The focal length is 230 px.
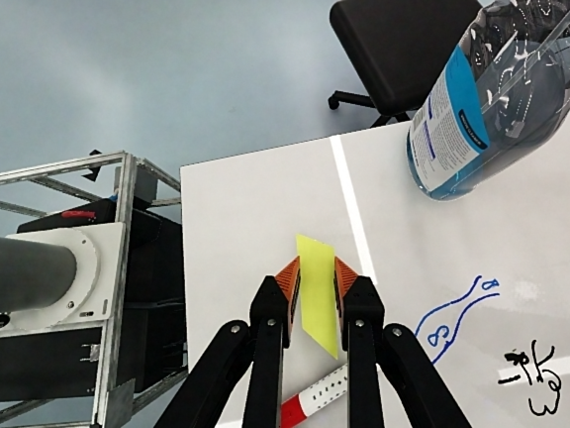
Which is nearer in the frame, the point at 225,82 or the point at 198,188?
the point at 198,188

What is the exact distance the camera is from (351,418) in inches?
3.04

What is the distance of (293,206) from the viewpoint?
26.8cm

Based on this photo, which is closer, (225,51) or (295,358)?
(295,358)

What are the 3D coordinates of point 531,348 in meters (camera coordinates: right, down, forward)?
(0.239, 0.128, 0.188)

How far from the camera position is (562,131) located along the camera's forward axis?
240 mm

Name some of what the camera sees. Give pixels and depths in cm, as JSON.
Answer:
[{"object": "spray bottle", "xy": [523, 96], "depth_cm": 11.9}]

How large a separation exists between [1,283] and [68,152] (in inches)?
51.81

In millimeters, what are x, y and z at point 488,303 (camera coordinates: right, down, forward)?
(209, 90, 205)

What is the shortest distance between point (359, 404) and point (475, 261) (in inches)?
8.85

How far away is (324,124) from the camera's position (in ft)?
3.94

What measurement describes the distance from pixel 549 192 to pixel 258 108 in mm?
1287

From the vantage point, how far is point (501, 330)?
0.645ft

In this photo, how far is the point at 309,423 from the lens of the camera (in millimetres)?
205

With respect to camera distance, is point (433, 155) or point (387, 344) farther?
point (433, 155)

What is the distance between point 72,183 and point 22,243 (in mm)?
1112

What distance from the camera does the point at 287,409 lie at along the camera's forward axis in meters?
0.20

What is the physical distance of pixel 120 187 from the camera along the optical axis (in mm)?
558
